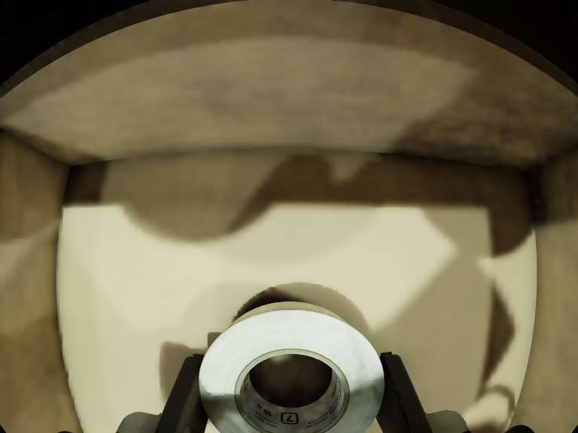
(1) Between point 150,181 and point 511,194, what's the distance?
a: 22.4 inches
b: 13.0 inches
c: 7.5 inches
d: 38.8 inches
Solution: c
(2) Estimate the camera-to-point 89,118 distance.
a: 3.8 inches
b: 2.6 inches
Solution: b
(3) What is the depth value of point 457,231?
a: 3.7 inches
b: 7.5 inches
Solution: a
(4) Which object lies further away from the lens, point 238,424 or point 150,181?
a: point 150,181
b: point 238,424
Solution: a
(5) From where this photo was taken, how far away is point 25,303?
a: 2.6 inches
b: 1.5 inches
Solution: a
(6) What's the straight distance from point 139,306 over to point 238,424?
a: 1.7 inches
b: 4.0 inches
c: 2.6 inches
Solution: c
